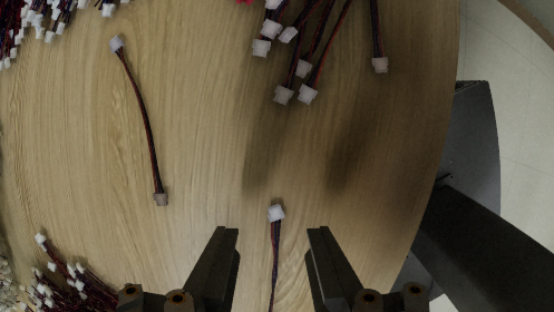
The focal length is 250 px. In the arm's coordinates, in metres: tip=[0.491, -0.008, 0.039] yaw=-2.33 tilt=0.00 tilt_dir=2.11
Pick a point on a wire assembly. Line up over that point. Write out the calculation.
Wire assembly: pixel (278, 213)
Spot straight below the gripper: (272, 224)
Gap right in the picture ≈ 0.004 m
Gap up in the picture ≈ 0.009 m
Picture right, in the arm's axes = (cos(yaw), sin(yaw)) = (cos(-2.33), sin(-2.33)) = (-0.688, -0.725)
Picture up, in the arm's axes = (-sin(yaw), cos(yaw)) = (0.725, -0.688)
Move = gap right · picture right + gap up · picture up = 0.004 · (-0.688, -0.725) + 0.009 · (0.725, -0.688) = (0.004, -0.009) m
New position = tip + move = (0.491, -0.008) + (0.004, -0.009) = (0.495, -0.017) m
Distance to move = √(0.004² + (-0.009)²) = 0.010 m
Already lined up (within 0.02 m)? 0.010 < 0.02, so yes
